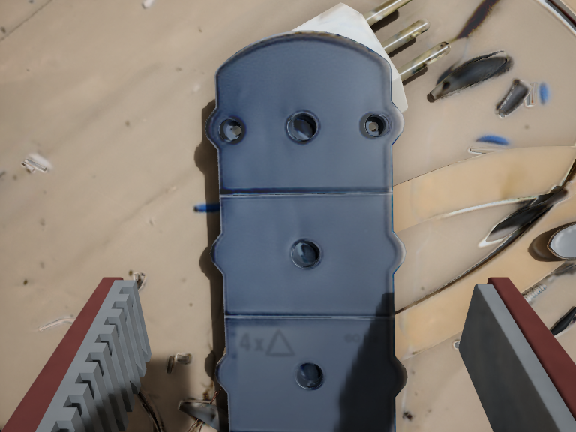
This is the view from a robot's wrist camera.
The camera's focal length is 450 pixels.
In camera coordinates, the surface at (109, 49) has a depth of 5.7in.
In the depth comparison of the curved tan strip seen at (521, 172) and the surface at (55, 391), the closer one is the surface at (55, 391).
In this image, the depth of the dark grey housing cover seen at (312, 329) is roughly 4.9in.
